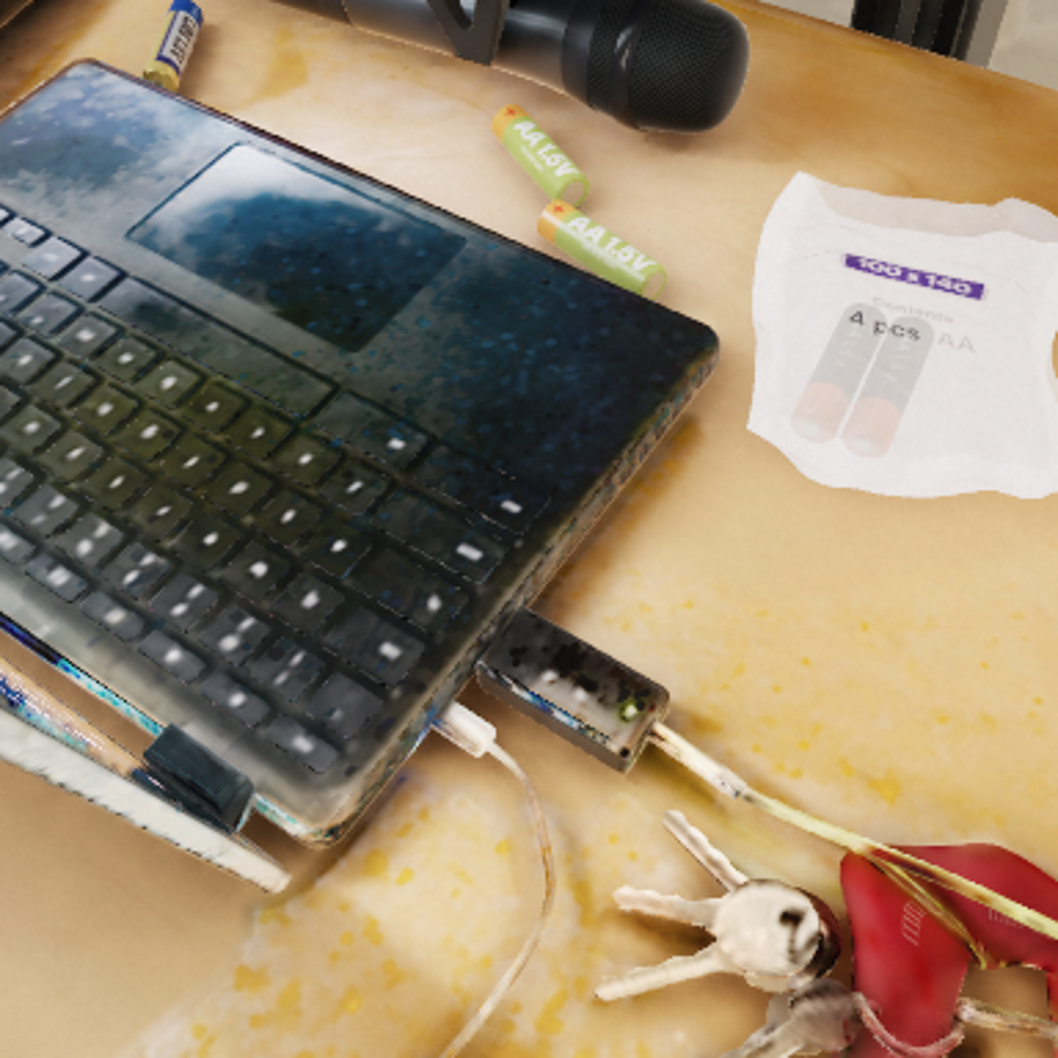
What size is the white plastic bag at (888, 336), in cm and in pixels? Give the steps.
Actual span ≈ 9.0 cm
Edges: (755, 326), (1051, 349)
Apparent span = √((1051 − 755)² + (349 − 326)²) = 297 px
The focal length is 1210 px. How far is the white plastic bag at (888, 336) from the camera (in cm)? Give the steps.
Depth = focal length × actual span ÷ apparent span = 1210 × 9.0 ÷ 297 = 36.7 cm
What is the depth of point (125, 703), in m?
0.326
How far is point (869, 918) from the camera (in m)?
0.285
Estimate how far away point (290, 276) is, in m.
0.414
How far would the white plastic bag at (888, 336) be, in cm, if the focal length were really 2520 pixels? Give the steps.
Depth = focal length × actual span ÷ apparent span = 2520 × 9.0 ÷ 297 = 76.4 cm
